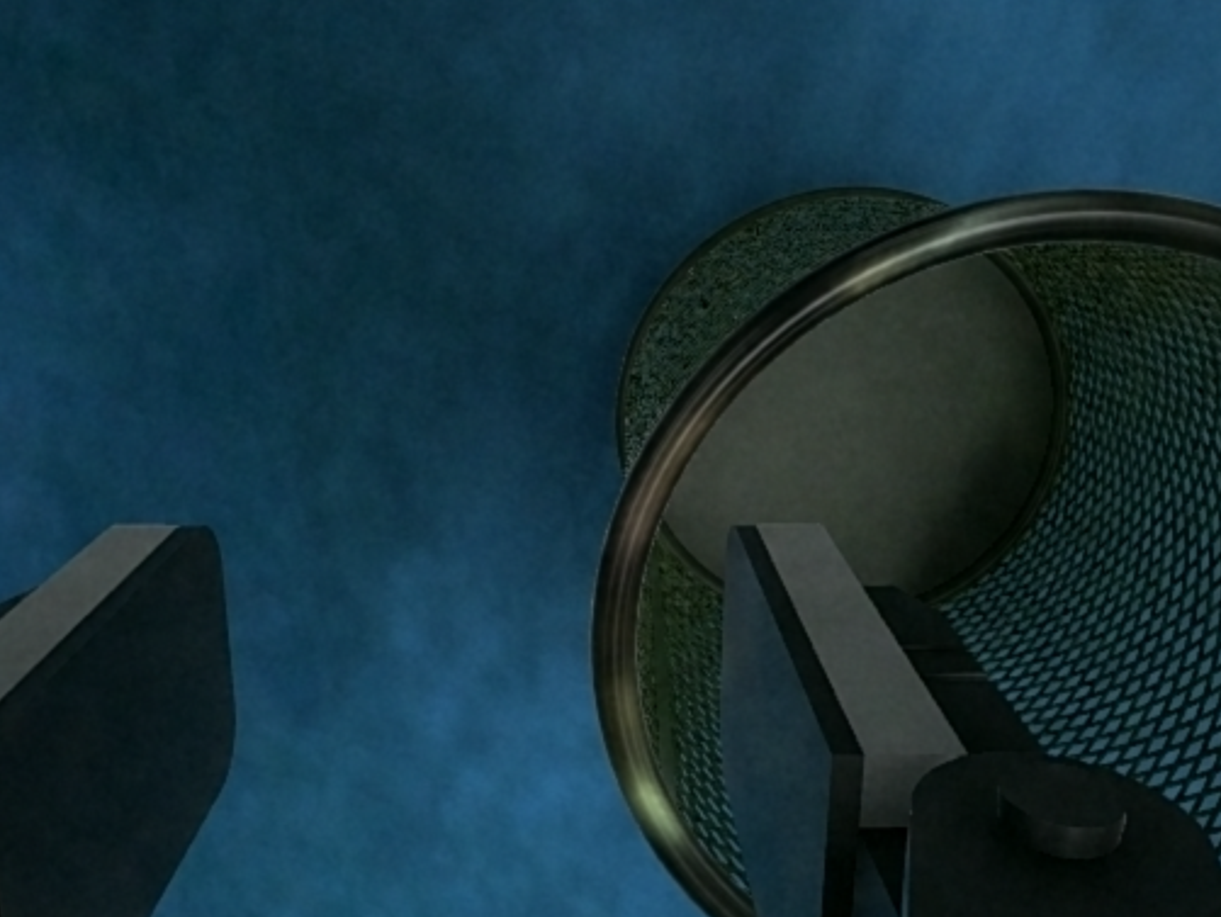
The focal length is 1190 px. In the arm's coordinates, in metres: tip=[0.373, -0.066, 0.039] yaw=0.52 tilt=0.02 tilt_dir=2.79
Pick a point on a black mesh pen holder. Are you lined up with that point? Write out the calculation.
Black mesh pen holder: at (852, 295)
Going straight down, the gripper lands at: (541, 365)
Offset right in the image ≈ 0.032 m
Offset up in the image ≈ 0.026 m
Image right, in the arm's axes = (cos(yaw), sin(yaw)) = (cos(0.52), sin(0.52)) = (0.868, 0.497)
Image up, in the arm's axes = (-sin(yaw), cos(yaw)) = (-0.497, 0.868)
Move = offset right * image right + offset up * image up = 0.032 * (0.868, 0.497) + 0.026 * (-0.497, 0.868) = (0.015, 0.038) m
New position = tip + move = (0.373, -0.066) + (0.015, 0.038) = (0.388, -0.028) m
Length of the move = sqrt(0.015^2 + 0.038^2) = 0.041 m
Lined up (within 0.02 m)? 0.041 >= 0.02, so no
